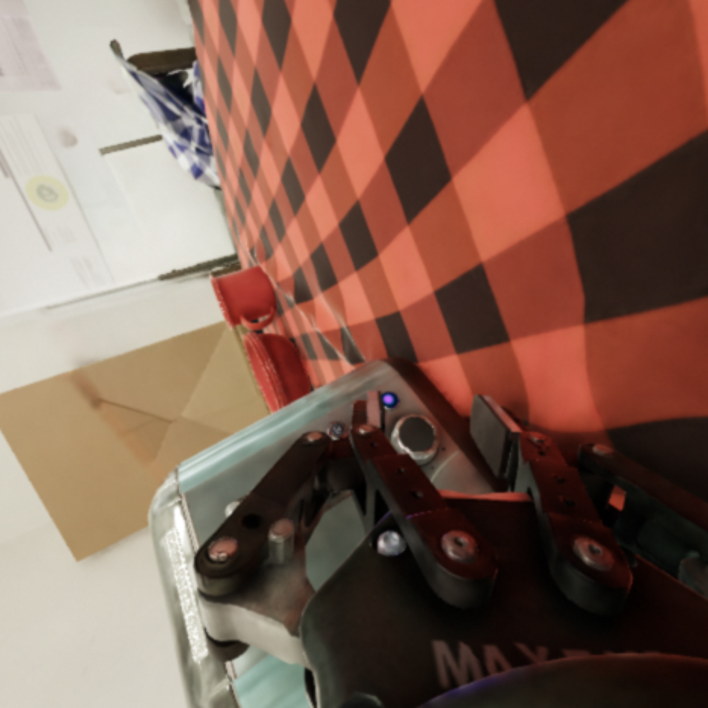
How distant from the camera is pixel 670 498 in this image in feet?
0.299

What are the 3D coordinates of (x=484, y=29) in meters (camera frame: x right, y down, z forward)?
(0.046, -0.116, 0.116)

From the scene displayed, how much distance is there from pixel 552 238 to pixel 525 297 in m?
0.027

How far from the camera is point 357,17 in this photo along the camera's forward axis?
0.164m

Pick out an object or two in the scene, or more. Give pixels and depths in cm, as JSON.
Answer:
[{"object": "red mug", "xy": [238, 299], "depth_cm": 49.3}, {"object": "red bowl", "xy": [284, 354], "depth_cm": 48.9}]

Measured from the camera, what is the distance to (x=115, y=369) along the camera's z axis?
0.939 metres

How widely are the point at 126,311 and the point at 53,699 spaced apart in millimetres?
1065

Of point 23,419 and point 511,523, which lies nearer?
point 511,523

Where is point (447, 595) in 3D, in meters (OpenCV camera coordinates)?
(0.017, 0.044, 0.061)

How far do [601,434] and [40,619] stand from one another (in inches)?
50.52

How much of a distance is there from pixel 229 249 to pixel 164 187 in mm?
291

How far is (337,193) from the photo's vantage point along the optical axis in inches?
9.59

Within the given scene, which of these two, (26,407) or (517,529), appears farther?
(26,407)

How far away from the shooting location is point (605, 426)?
12.1cm

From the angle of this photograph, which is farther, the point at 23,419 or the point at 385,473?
the point at 23,419

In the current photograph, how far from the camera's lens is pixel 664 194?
8.9cm

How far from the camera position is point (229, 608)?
67mm

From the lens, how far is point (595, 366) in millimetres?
115
